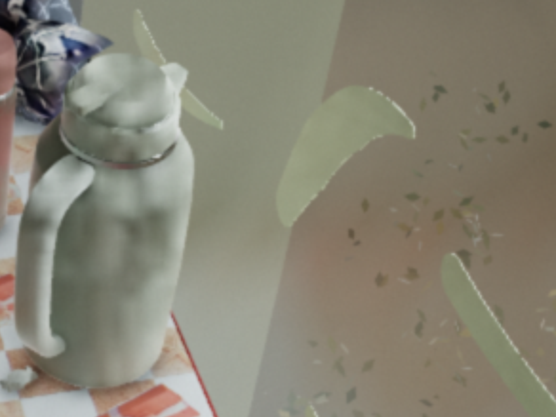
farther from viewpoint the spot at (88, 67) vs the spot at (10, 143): The spot at (10, 143)
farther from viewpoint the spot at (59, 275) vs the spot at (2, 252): The spot at (2, 252)
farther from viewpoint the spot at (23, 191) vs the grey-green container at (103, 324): The spot at (23, 191)
